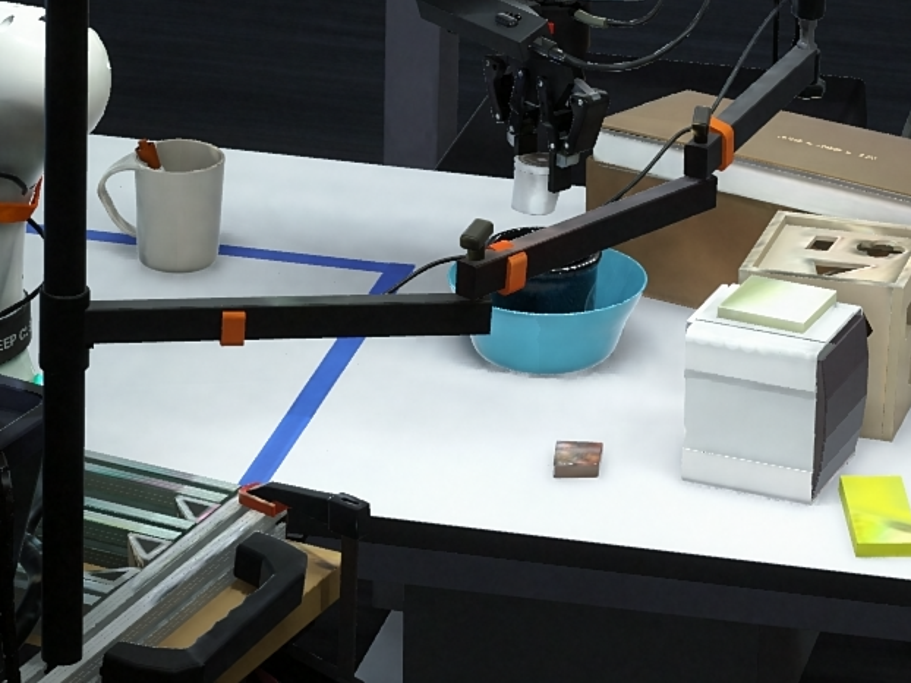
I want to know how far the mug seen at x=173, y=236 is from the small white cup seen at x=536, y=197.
About 0.39 m
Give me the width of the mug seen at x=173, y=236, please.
About 0.11 m
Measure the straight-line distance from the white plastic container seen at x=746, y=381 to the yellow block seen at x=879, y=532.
About 0.17 m
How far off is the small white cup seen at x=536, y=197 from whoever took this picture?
About 4.15 m
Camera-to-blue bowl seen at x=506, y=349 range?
About 4.17 m
